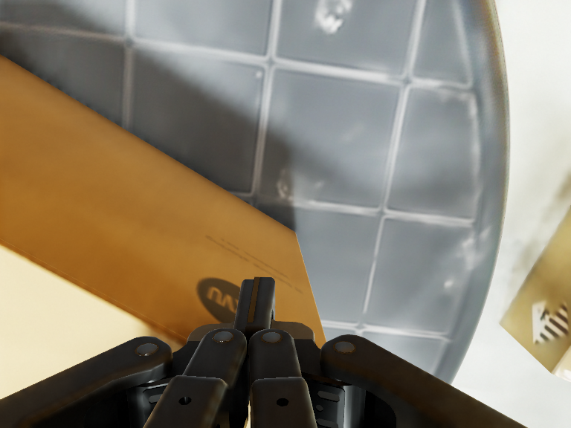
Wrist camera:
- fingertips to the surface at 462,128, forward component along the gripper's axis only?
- 208 mm
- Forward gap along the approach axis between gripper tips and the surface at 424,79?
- 208 mm
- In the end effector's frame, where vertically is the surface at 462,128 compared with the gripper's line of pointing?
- Up 40 mm
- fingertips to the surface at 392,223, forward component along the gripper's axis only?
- 205 mm
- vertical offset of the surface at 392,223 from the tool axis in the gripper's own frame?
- Down 34 mm
